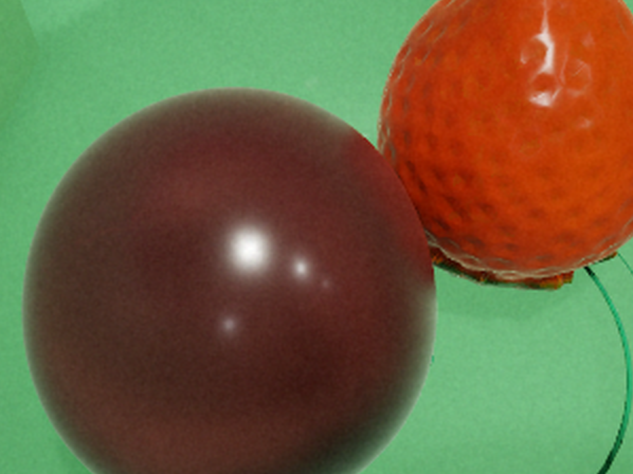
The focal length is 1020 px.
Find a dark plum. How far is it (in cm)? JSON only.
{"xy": [291, 339], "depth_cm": 10.7}
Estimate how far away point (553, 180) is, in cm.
12.9
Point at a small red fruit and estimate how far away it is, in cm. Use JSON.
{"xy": [507, 106], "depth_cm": 12.9}
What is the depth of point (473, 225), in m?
0.136
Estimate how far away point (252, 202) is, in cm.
10.9
